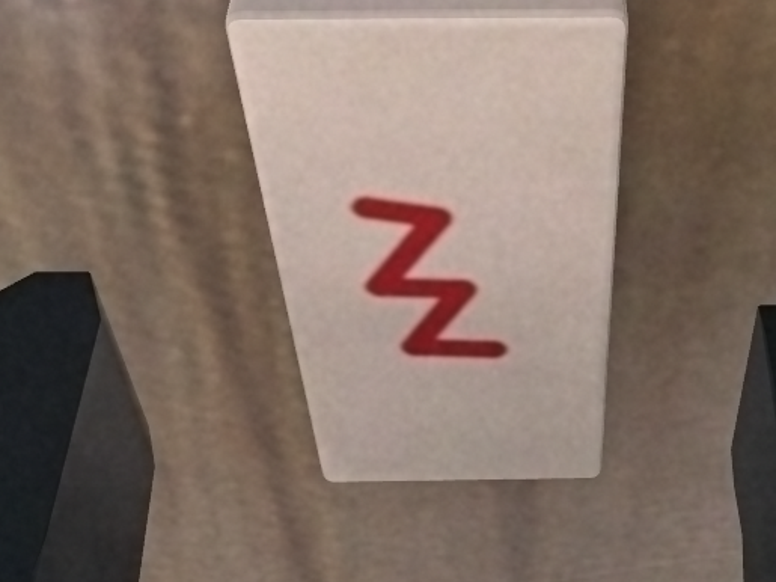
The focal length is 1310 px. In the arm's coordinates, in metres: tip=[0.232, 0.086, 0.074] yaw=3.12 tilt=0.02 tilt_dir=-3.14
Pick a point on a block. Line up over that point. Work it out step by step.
Block: pixel (455, 222)
Spot straight below the gripper: (445, 306)
Error right in the image ~ 0.002 m
Error up in the image ~ 0.011 m
Image right, in the arm's axes = (cos(yaw), sin(yaw)) = (cos(3.12), sin(3.12)) = (-1.000, 0.022)
Image up, in the arm's axes = (-sin(yaw), cos(yaw)) = (-0.022, -1.000)
Move = error right * image right + error up * image up = 0.002 * (-1.000, 0.022) + 0.011 * (-0.022, -1.000) = (-0.002, -0.011) m
New position = tip + move = (0.232, 0.086) + (-0.002, -0.011) = (0.230, 0.075) m
Length of the move = sqrt((-0.002)**2 + (-0.011)**2) = 0.011 m
Lined up to begin with (within 0.02 m)? 0.011 < 0.02, so yes
